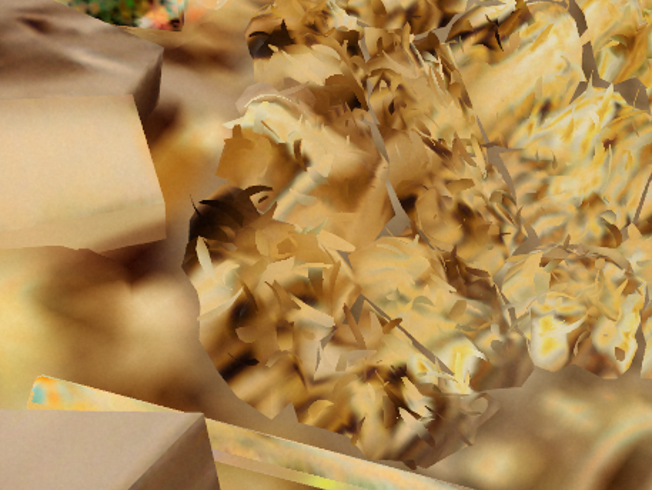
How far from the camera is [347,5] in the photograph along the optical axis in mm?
395

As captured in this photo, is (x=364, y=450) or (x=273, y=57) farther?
(x=273, y=57)

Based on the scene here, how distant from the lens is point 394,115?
368mm

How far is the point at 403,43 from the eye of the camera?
0.386 metres

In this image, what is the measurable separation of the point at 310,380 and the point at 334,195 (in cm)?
6.4

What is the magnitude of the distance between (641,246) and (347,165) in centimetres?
11.8

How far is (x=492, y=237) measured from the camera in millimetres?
358

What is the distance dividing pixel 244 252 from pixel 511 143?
0.473 ft

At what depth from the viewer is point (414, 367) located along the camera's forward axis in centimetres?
30.8

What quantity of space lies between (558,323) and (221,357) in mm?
115

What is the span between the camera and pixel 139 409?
0.837 feet

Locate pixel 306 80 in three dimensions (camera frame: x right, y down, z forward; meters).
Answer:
(-0.007, -0.058, 0.356)

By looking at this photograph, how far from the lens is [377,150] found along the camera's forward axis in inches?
13.97

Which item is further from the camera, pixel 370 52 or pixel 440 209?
pixel 370 52

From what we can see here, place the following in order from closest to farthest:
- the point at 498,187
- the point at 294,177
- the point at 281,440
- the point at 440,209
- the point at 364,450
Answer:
the point at 281,440 < the point at 364,450 < the point at 294,177 < the point at 440,209 < the point at 498,187

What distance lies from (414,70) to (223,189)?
0.343ft

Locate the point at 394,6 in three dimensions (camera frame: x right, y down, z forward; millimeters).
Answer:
(27, -94, 400)

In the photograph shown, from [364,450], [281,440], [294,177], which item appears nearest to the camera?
[281,440]

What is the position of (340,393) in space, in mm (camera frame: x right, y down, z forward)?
(4, 43, 292)

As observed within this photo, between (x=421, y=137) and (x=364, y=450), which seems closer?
(x=364, y=450)

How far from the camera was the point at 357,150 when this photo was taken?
337 mm

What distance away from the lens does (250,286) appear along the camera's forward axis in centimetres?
28.9
